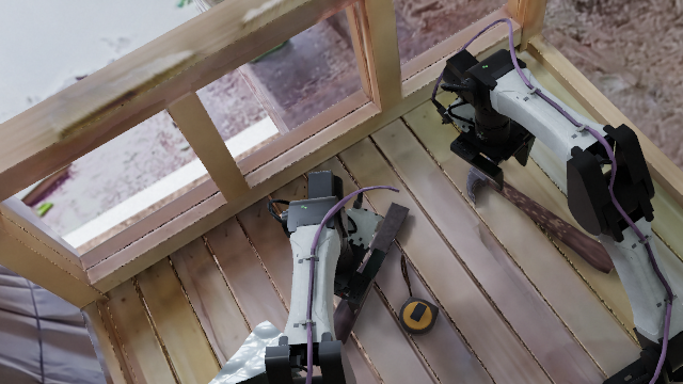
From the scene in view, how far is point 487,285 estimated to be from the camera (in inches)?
45.85

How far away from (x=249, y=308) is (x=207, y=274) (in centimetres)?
11.6

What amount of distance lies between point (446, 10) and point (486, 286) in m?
1.504

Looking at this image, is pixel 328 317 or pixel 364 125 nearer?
pixel 328 317

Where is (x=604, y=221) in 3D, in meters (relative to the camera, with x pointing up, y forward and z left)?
(-0.038, 0.830, -0.341)

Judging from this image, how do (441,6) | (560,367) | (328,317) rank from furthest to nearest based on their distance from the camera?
1. (441,6)
2. (560,367)
3. (328,317)

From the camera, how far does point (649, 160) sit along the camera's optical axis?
1.193 meters

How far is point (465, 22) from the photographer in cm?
235.0

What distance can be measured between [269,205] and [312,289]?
0.590 feet

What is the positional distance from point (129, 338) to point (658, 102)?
1736 mm

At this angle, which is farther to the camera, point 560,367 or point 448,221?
point 448,221

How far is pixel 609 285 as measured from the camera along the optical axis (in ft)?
3.705

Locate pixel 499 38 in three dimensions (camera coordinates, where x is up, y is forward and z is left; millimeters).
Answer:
(315, 1318, -326)

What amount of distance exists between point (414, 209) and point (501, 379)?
1.163 feet

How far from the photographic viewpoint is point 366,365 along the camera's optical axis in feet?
3.717

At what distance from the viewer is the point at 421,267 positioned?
120.1cm

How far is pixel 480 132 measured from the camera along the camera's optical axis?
42.12 inches

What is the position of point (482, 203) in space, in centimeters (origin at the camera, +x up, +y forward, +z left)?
(-2.2, 124.0, -27.4)

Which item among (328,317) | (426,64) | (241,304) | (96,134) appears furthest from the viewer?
(426,64)

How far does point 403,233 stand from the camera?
4.062 feet

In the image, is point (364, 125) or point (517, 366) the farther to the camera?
point (364, 125)

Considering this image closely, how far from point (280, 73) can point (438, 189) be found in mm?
1293

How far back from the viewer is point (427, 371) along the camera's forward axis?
111.1 cm
